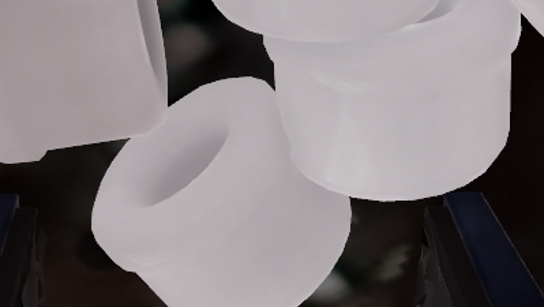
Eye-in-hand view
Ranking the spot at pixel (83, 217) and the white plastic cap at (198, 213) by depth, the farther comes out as the spot at pixel (83, 217).
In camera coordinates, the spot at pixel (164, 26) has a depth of 119 mm.
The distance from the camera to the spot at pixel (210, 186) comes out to 107 mm.
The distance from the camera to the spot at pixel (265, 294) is 112 mm.
